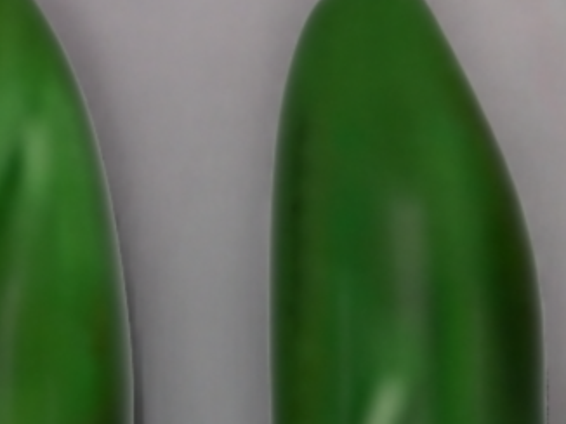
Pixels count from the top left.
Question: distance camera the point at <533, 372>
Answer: It's 178mm away.

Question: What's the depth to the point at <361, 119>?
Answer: 186mm, roughly.

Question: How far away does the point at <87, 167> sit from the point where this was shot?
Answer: Approximately 196mm.

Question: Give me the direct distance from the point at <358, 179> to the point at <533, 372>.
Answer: 40mm

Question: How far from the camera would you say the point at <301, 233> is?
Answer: Roughly 183mm.

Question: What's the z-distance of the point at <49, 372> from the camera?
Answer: I'd estimate 177mm.

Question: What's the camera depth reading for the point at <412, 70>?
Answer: Maybe 190mm.

